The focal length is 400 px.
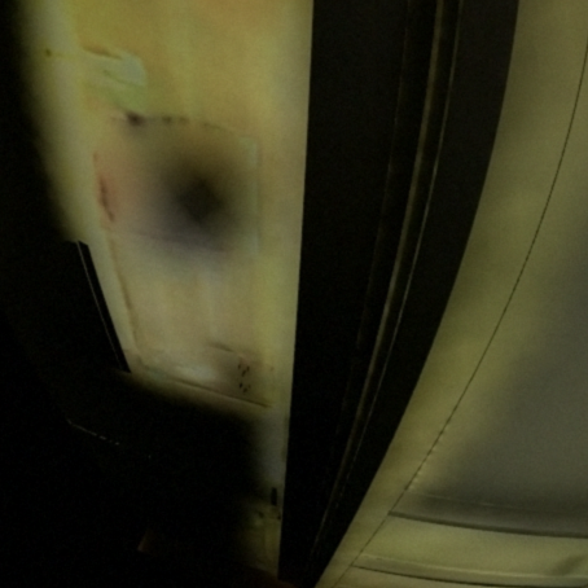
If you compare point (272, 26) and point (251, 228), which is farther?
point (251, 228)

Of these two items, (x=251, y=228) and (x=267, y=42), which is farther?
(x=251, y=228)

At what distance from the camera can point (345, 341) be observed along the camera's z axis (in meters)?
0.430

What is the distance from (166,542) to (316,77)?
1.750 metres

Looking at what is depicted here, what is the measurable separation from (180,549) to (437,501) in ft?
4.516

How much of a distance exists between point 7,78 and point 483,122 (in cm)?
50.3

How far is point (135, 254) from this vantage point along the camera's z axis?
1.506ft

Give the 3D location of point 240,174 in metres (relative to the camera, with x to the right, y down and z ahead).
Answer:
(-0.050, -0.113, 0.361)

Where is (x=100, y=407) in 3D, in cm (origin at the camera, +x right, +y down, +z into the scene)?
(-42.0, 24.2, 76.3)

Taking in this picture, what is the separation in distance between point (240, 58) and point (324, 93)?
0.081 m

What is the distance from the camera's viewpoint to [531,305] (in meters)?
0.267

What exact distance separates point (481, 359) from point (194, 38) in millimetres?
369

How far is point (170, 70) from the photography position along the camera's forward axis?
310 mm

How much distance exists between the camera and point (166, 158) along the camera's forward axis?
36.9 cm

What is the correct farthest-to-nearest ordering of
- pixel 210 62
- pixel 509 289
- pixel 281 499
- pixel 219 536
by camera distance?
pixel 219 536 > pixel 281 499 > pixel 210 62 > pixel 509 289

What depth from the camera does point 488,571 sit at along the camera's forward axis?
2.036 ft

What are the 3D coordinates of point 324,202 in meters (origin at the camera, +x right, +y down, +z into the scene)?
(0.027, -0.080, 0.339)

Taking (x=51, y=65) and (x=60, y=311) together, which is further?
(x=60, y=311)

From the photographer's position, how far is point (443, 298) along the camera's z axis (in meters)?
0.284

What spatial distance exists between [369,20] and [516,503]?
1.900ft

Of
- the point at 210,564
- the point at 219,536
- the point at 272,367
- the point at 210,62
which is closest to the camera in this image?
the point at 210,62

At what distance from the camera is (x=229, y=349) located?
516 millimetres

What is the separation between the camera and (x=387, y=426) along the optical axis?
390 mm
